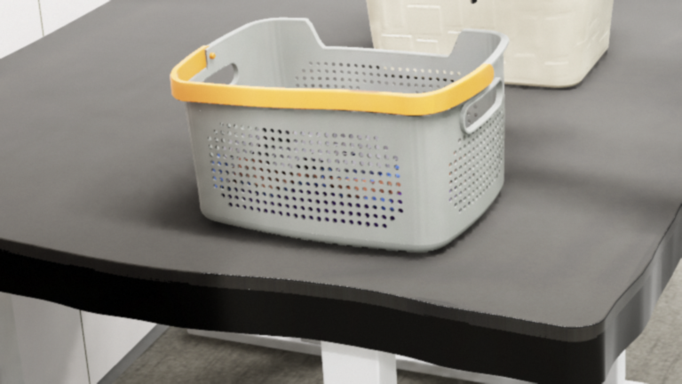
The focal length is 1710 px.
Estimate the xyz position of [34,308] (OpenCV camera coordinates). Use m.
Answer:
(-0.541, 0.206, 3.008)

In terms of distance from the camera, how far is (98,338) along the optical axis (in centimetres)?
320.5

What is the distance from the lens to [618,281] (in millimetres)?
1879

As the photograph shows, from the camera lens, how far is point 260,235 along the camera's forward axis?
2051 mm

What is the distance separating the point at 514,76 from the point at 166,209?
60.4 cm

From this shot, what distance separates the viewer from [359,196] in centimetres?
195.4

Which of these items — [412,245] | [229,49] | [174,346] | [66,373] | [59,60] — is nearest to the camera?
[412,245]

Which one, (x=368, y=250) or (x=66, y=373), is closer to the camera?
(x=368, y=250)

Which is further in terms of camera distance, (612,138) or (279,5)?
(279,5)

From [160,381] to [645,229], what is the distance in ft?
4.874

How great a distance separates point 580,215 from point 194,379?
138.7cm

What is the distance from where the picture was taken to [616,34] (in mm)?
2674

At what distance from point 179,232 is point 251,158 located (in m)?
0.146

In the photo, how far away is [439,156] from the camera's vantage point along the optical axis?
75.48 inches

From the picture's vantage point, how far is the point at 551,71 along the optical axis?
244.2cm

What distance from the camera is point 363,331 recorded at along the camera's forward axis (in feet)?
6.303

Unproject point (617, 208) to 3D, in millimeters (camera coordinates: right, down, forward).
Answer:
(334, 20, 2060)
